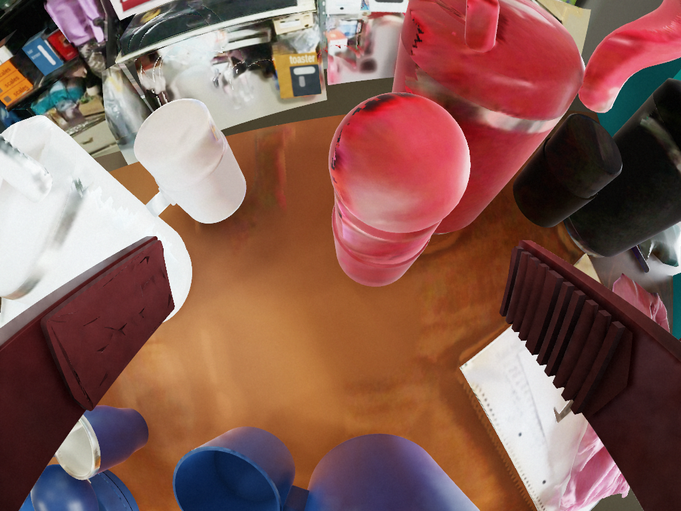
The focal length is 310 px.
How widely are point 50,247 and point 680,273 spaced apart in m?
0.731

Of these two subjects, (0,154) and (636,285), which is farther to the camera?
(636,285)

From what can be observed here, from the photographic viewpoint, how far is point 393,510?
109 mm

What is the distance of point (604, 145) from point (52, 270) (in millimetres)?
428

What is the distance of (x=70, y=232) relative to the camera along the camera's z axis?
137 millimetres

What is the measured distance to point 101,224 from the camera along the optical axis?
164 mm

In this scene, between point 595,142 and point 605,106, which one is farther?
point 595,142

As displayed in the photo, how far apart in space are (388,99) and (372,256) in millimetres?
102

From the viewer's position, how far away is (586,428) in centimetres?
24.0

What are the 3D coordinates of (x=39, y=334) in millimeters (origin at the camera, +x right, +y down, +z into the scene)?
(-50, 13, 34)

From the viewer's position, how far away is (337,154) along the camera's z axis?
0.455ft

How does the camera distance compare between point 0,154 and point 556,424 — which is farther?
point 556,424

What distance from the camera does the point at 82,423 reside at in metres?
0.170

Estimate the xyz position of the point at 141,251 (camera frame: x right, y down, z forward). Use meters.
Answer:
(-0.048, -0.001, 0.065)

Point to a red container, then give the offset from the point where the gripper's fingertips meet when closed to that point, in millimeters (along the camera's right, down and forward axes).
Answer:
(390, 140), offset (21, -53, 43)

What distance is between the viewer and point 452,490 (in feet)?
0.456

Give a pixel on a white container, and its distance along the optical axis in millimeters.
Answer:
[183, 146], 200 millimeters

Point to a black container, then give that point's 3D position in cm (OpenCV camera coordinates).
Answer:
(580, 144), at (19.8, -9.2, 19.4)

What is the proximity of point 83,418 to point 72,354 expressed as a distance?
0.811 feet

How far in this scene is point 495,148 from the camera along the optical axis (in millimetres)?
169
